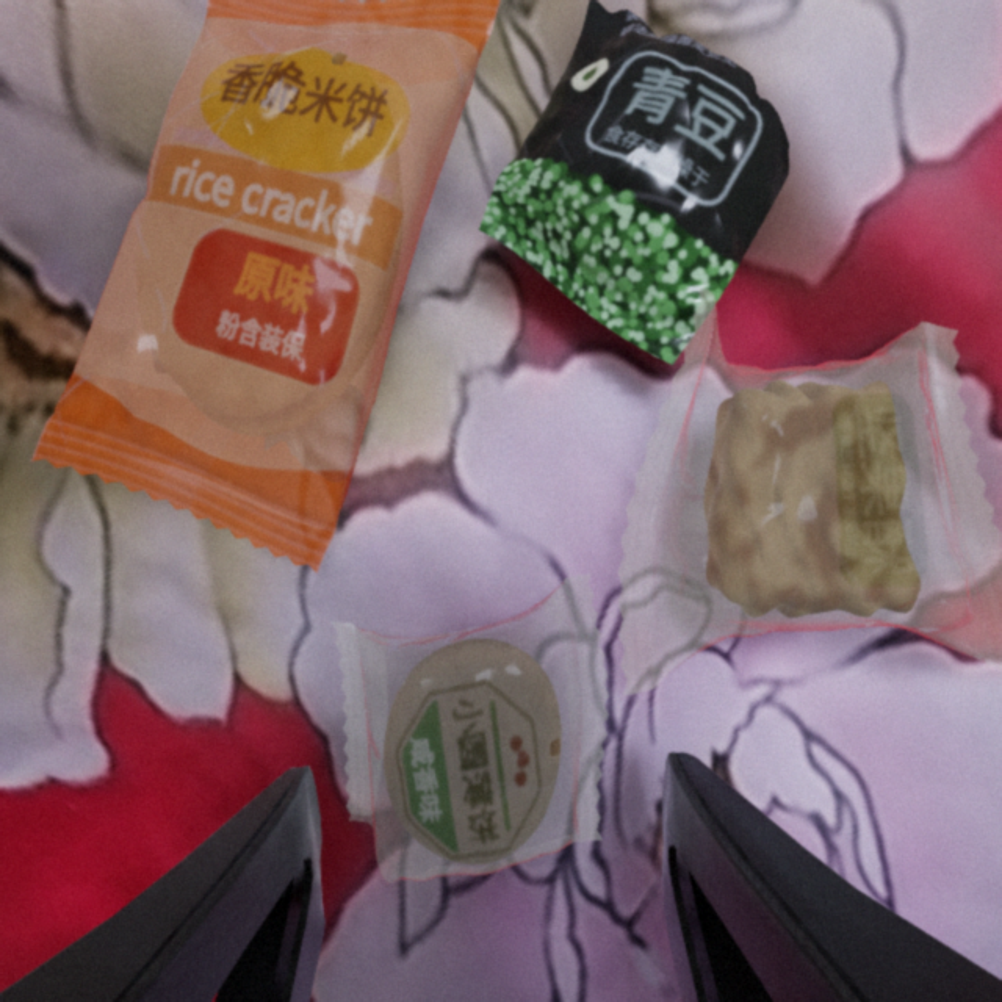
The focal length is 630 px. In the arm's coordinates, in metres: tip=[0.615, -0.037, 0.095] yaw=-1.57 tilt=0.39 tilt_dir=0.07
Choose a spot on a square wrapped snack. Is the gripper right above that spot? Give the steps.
Square wrapped snack: at (752, 555)
Where the gripper would land: (488, 782)
Error right in the image: about 0.041 m
Error up in the image: about 0.035 m
Image right, in the arm's axes = (cos(yaw), sin(yaw)) = (cos(-1.57), sin(-1.57)) = (0.001, -1.000)
Image up, in the arm's axes = (-sin(yaw), cos(yaw)) = (1.000, 0.001)
Move = error right * image right + error up * image up = 0.041 * (0.001, -1.000) + 0.035 * (1.000, 0.001) = (0.035, -0.041) m
Goal = tip + move = (0.615, -0.037) + (0.035, -0.041) = (0.650, -0.078) m
Length of the move = sqrt(0.035^2 + (-0.041)^2) = 0.054 m
Lined up (within 0.02 m)? 0.054 >= 0.02, so no
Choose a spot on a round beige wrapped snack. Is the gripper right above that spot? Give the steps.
Round beige wrapped snack: at (479, 746)
Where the gripper would land: (488, 782)
Error right in the image: about -0.001 m
Error up in the image: about 0.006 m
Image right, in the arm's axes = (cos(yaw), sin(yaw)) = (cos(-1.57), sin(-1.57)) = (0.001, -1.000)
Image up, in the arm's axes = (-sin(yaw), cos(yaw)) = (1.000, 0.001)
Move = error right * image right + error up * image up = -0.001 * (0.001, -1.000) + 0.006 * (1.000, 0.001) = (0.006, 0.001) m
Goal = tip + move = (0.615, -0.037) + (0.006, 0.001) = (0.621, -0.036) m
Length of the move = sqrt(0.006^2 + 0.001^2) = 0.006 m
Lined up (within 0.02 m)? 0.006 < 0.02, so yes
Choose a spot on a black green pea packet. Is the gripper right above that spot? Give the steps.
Black green pea packet: at (600, 210)
Where the gripper would land: (488, 782)
Error right in the image: about 0.023 m
Error up in the image: about 0.094 m
Image right, in the arm's axes = (cos(yaw), sin(yaw)) = (cos(-1.57), sin(-1.57)) = (0.001, -1.000)
Image up, in the arm's axes = (-sin(yaw), cos(yaw)) = (1.000, 0.001)
Move = error right * image right + error up * image up = 0.023 * (0.001, -1.000) + 0.094 * (1.000, 0.001) = (0.094, -0.023) m
Goal = tip + move = (0.615, -0.037) + (0.094, -0.023) = (0.709, -0.060) m
Length of the move = sqrt(0.094^2 + (-0.023)^2) = 0.097 m
Lined up (within 0.02 m)? 0.097 >= 0.02, so no
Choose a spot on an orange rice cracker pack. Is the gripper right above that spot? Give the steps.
Orange rice cracker pack: at (277, 404)
Where the gripper would land: (488, 782)
Error right in the image: about -0.031 m
Error up in the image: about 0.061 m
Image right, in the arm's axes = (cos(yaw), sin(yaw)) = (cos(-1.57), sin(-1.57)) = (0.001, -1.000)
Image up, in the arm's axes = (-sin(yaw), cos(yaw)) = (1.000, 0.001)
Move = error right * image right + error up * image up = -0.031 * (0.001, -1.000) + 0.061 * (1.000, 0.001) = (0.061, 0.031) m
Goal = tip + move = (0.615, -0.037) + (0.061, 0.031) = (0.676, -0.006) m
Length of the move = sqrt(0.061^2 + 0.031^2) = 0.068 m
Lined up (within 0.02 m)? 0.068 >= 0.02, so no
